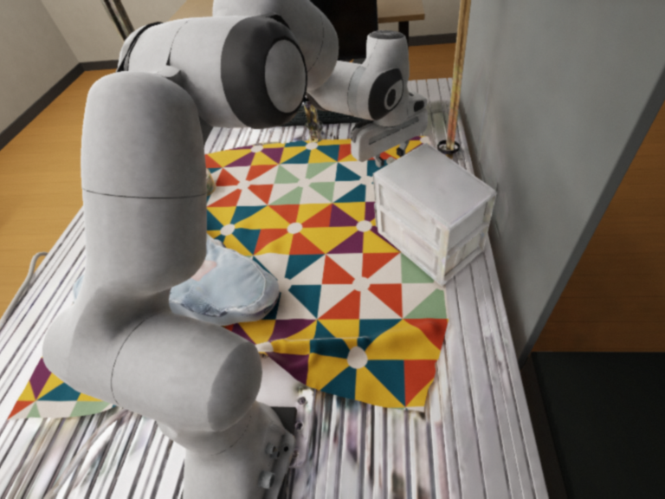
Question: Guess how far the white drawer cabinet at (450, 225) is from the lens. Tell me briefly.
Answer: 0.747 metres, roughly.

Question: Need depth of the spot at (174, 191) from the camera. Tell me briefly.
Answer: Roughly 0.370 metres.

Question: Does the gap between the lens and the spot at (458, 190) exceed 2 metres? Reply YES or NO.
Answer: NO

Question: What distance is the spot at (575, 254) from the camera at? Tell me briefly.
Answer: Roughly 0.597 metres.

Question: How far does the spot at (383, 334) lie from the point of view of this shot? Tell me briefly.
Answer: Somewhere near 0.811 metres.

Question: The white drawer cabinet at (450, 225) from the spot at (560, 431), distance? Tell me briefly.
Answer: My estimate is 0.439 metres.

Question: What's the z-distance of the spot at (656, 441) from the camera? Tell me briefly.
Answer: The camera is 0.680 metres from the spot at (656, 441).

